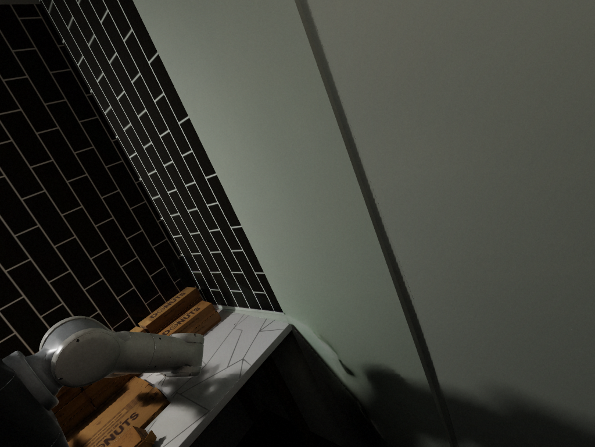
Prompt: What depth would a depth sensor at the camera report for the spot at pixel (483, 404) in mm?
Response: 890 millimetres from the camera.

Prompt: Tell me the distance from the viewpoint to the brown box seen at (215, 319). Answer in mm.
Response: The camera is 1488 millimetres from the brown box seen at (215, 319).

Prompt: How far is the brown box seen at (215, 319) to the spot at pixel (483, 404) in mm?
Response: Roughly 1080 millimetres.

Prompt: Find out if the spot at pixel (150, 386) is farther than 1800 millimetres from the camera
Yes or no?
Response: No

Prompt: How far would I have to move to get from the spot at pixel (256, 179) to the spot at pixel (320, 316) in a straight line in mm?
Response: I get 525 millimetres.

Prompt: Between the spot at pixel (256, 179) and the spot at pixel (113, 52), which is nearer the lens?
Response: That would be the spot at pixel (256, 179).

